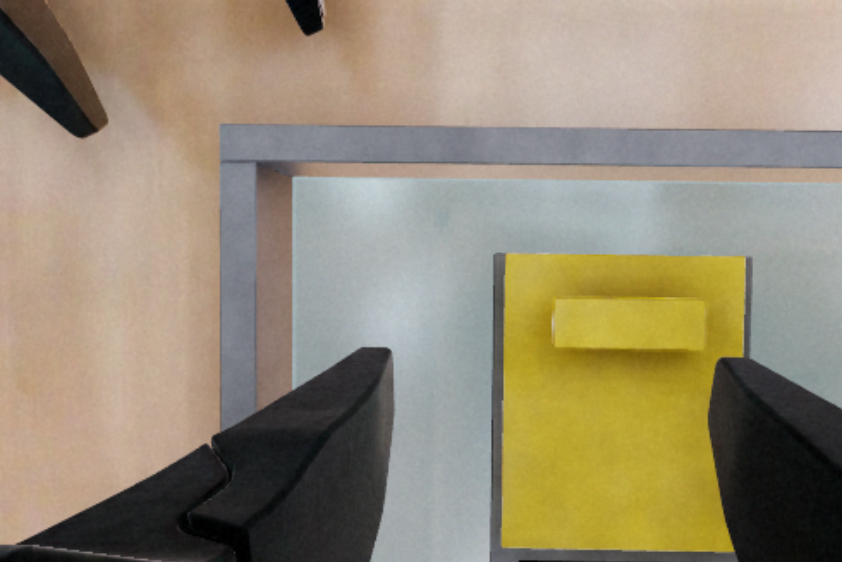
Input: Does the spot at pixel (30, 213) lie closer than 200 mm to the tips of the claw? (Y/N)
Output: Y
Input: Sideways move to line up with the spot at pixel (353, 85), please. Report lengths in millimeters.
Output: Left 42 mm
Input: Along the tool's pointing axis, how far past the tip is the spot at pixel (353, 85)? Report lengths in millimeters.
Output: ~93 mm
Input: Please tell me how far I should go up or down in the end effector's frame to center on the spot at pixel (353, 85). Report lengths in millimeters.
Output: Up 23 mm
